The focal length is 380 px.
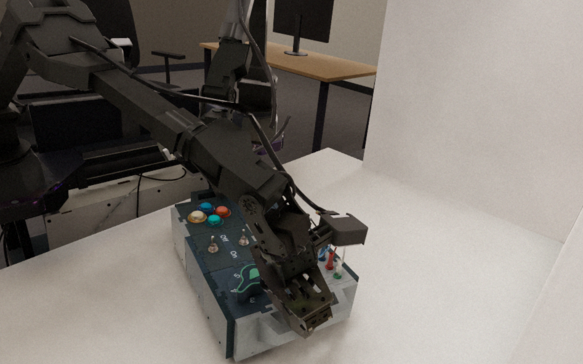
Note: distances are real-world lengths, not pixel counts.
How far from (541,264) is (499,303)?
0.675 ft

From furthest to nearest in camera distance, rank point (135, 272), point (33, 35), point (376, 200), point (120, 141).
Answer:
point (376, 200) > point (120, 141) > point (135, 272) > point (33, 35)

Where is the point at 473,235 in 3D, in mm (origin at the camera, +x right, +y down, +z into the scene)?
(434, 127, 906)

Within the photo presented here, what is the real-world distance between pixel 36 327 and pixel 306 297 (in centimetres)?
41.8

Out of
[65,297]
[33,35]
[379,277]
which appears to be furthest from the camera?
[379,277]

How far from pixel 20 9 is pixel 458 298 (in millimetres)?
782

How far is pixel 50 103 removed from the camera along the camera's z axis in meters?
0.81

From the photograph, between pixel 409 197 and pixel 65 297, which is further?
pixel 409 197

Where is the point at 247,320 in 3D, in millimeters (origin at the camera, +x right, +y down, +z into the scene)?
(-59, 183, 504)

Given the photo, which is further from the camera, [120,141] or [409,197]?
[409,197]

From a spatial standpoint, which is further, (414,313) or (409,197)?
(409,197)

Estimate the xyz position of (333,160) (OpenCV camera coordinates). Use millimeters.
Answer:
(137, -71, 1234)

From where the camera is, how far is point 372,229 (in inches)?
34.92

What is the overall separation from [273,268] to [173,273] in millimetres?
309

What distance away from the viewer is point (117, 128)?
36.94 inches

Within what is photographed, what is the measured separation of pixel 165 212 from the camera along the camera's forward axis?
0.87 m

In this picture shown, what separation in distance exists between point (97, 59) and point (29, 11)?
8.2 cm

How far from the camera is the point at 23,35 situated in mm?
424

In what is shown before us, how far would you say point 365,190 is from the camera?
1.06 m

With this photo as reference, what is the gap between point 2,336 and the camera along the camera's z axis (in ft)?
1.79

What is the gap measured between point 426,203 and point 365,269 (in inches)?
14.32

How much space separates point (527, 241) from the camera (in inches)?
35.47

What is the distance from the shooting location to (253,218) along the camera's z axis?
0.40m
